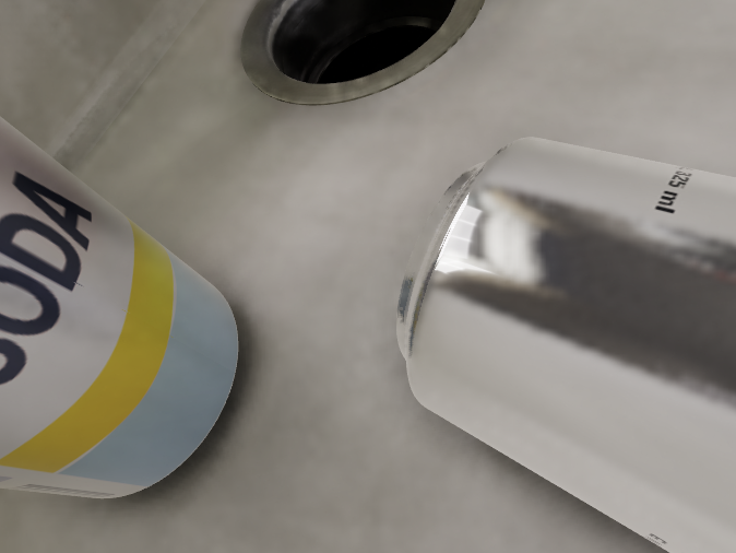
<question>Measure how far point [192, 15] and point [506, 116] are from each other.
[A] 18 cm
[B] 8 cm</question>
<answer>A</answer>
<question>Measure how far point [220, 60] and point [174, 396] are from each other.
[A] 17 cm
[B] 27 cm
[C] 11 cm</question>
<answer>A</answer>
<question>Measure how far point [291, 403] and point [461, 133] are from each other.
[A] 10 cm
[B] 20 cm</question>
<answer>A</answer>
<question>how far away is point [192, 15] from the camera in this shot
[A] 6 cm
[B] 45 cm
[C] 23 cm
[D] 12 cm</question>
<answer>C</answer>
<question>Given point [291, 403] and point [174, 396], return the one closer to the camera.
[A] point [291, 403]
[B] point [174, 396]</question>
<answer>B</answer>
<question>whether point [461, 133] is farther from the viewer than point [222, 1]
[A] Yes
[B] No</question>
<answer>B</answer>
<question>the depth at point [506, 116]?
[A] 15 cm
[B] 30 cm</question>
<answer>A</answer>
